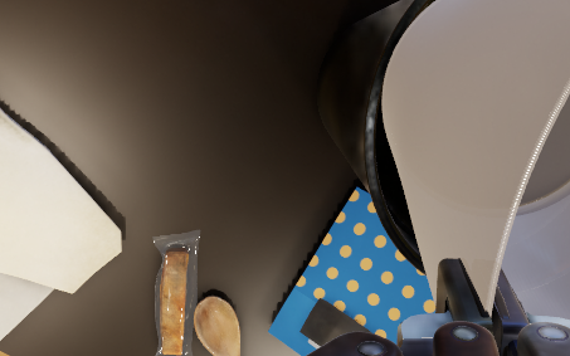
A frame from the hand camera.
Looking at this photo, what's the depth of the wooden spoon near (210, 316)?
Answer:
Roughly 75.4 cm.
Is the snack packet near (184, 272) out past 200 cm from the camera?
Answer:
no
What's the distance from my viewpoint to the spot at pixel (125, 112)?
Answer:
Somewhere near 68.4 cm.
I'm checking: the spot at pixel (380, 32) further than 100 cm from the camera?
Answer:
no
